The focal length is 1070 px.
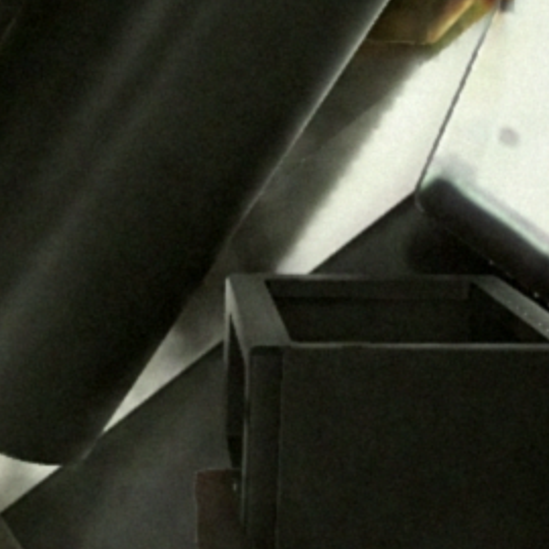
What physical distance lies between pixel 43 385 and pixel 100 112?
0.037m

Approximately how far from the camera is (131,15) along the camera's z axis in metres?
0.133

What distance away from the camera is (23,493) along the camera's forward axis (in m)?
0.184

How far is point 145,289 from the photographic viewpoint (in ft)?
0.469

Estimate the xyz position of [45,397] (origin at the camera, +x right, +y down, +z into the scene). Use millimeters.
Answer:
(-31, 17, 142)

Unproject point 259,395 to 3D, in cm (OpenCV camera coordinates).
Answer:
(-0.2, 1.5, 13.5)

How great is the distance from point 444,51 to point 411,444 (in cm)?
7.0

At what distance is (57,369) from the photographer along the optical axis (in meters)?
0.141

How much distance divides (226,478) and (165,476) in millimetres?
34

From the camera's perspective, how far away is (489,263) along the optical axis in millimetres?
186

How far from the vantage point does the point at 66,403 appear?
144 mm

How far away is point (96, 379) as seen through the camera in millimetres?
146

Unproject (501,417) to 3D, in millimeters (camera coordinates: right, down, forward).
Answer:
(29, 18, 139)

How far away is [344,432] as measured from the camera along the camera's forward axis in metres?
0.137

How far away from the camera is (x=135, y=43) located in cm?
13.3
